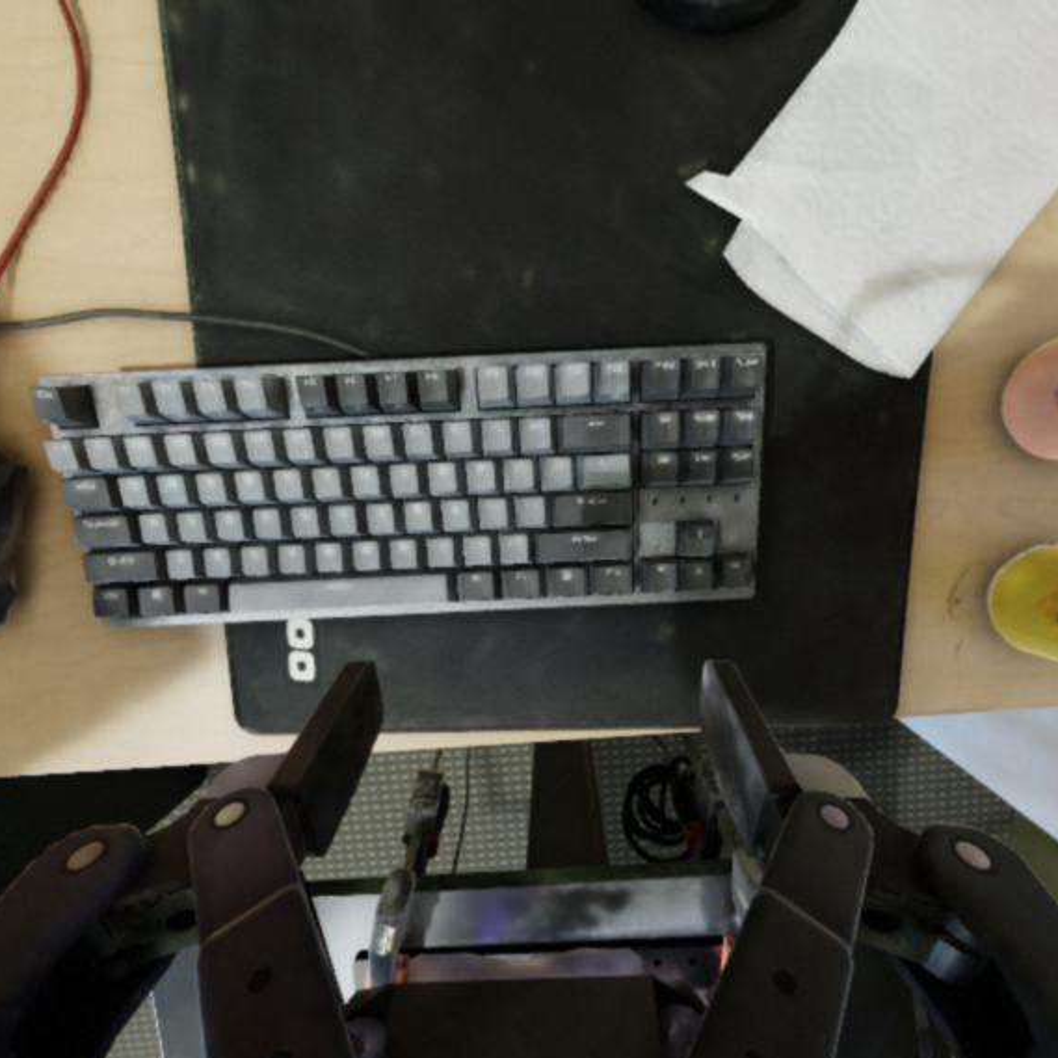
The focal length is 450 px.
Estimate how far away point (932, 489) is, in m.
0.262
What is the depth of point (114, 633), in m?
0.268
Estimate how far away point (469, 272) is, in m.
0.240
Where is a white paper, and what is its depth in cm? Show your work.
Position in the image: (893, 99)
Endpoints: (836, 39), (1046, 201)
Size in the image = sqrt((1046 - 836)**2 + (201 - 39)**2) = 265 px
Actual size ~ 13.4 cm
Distance = focal length * actual size / size in the image = 450 * 13.4 / 265 = 22.8 cm
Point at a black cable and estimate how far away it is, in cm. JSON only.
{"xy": [56, 318], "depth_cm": 24.0}
